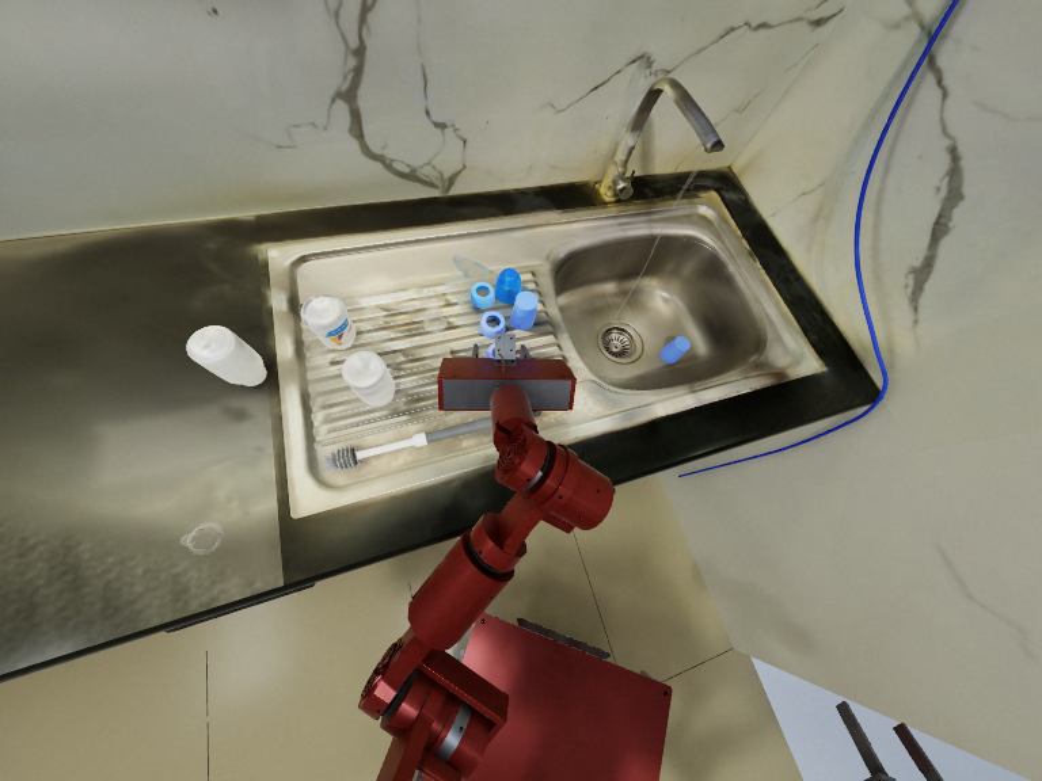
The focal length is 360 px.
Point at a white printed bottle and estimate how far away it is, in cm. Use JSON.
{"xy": [333, 324], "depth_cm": 49.0}
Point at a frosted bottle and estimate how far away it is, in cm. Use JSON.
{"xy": [217, 342], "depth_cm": 44.2}
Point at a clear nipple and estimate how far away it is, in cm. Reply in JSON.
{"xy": [212, 534], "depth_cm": 44.4}
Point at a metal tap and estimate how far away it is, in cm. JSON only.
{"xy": [707, 134], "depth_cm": 50.8}
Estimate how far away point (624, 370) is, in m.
0.829
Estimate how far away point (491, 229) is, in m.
0.693
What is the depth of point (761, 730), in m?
1.192
